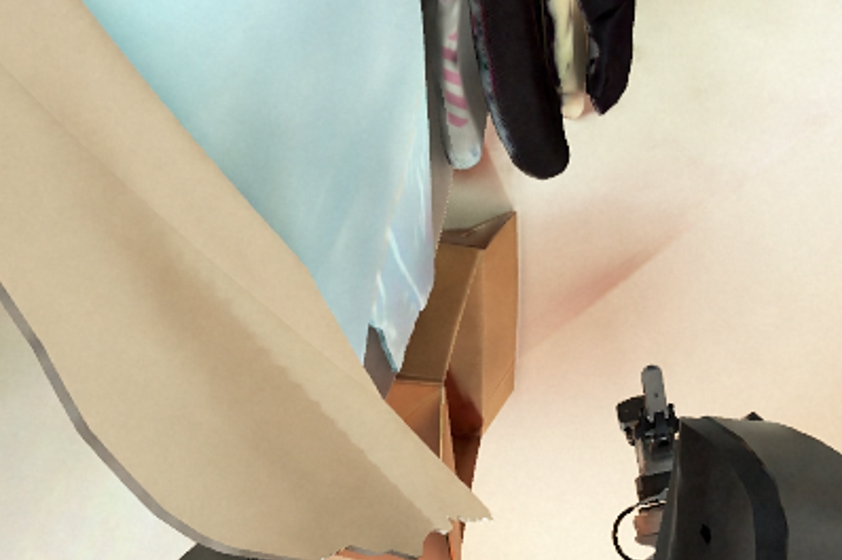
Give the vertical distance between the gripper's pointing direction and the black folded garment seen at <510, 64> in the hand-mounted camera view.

up by 3.6 inches

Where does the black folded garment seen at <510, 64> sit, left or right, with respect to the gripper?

right

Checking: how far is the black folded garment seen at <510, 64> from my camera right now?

17.7 inches

